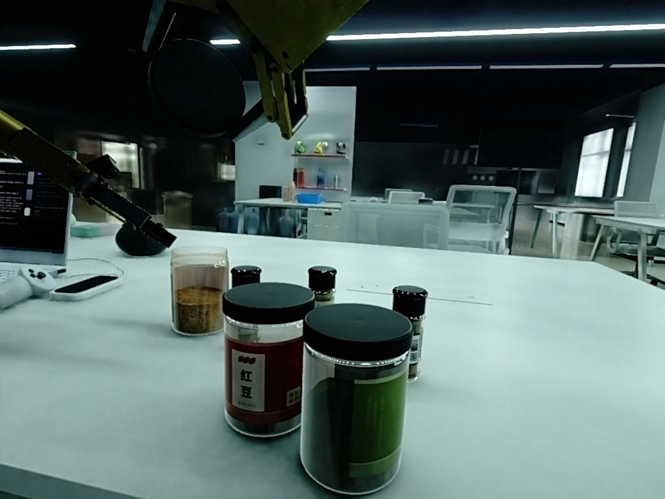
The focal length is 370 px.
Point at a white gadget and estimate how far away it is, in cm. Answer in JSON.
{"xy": [23, 288], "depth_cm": 63.6}
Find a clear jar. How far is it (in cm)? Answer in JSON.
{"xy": [366, 413], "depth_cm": 25.9}
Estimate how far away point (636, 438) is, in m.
0.35
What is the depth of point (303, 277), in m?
0.89
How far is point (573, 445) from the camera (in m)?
0.34
